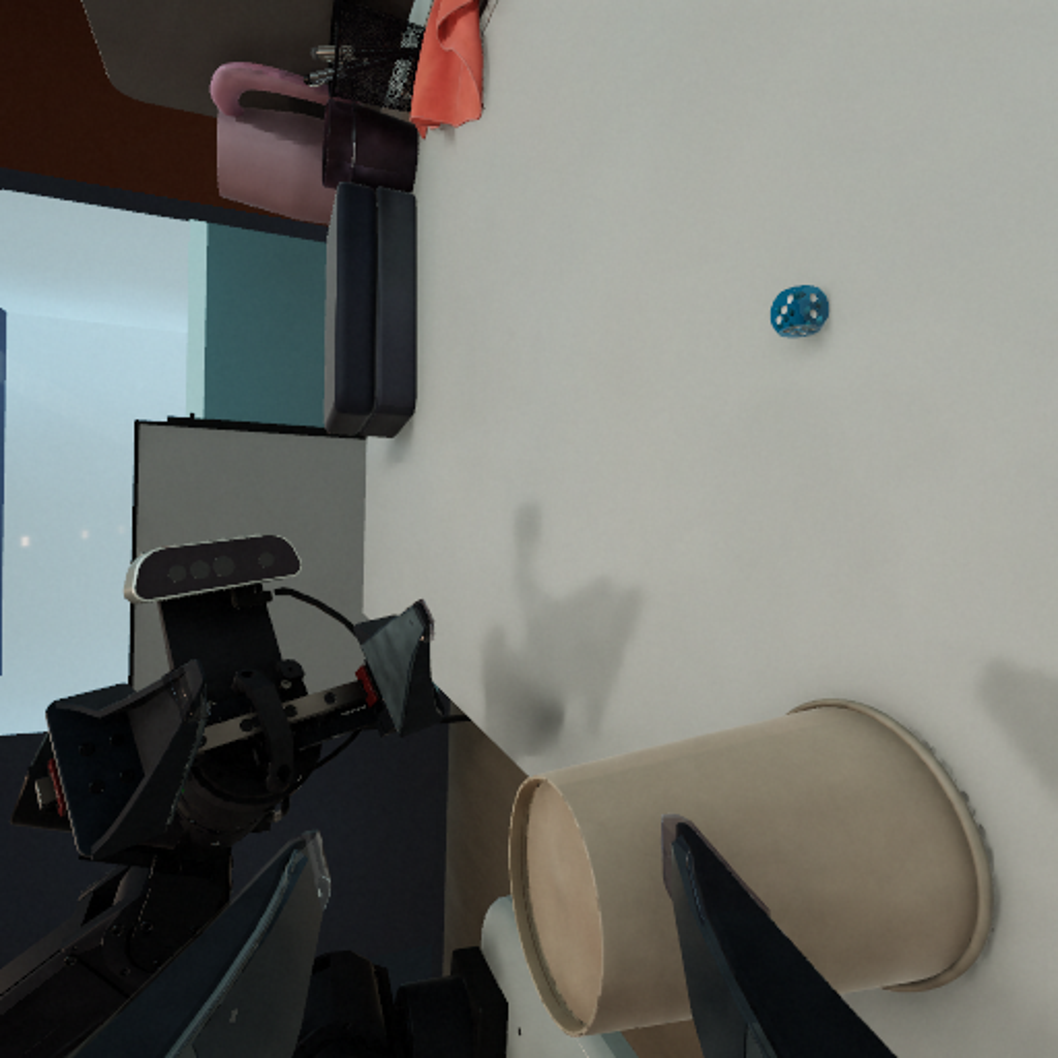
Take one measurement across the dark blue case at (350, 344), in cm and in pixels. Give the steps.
True span ≈ 27.7 cm
Edges: (349, 436), (352, 183)
Span in the image = √((352 − 349)² + (436 − 183)²) = 253 px
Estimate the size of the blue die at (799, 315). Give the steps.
True span ≈ 1.5 cm
Edges: (799, 285), (799, 336)
Span in the image = 336 − 285 = 51 px
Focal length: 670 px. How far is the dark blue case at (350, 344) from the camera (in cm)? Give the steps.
Depth = focal length × true span ÷ span in the image = 670 × 27.7 ÷ 253 = 73.4 cm
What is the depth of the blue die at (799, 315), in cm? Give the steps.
Depth = focal length × true span ÷ span in the image = 670 × 1.5 ÷ 51 = 19.7 cm
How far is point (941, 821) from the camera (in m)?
0.156
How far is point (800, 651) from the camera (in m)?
0.209
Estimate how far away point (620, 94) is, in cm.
32.3
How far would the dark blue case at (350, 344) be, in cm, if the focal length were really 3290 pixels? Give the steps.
Depth = focal length × true span ÷ span in the image = 3290 × 27.7 ÷ 253 = 360.2 cm
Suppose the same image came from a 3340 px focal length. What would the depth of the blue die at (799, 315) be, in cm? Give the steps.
Depth = focal length × true span ÷ span in the image = 3340 × 1.5 ÷ 51 = 98.2 cm
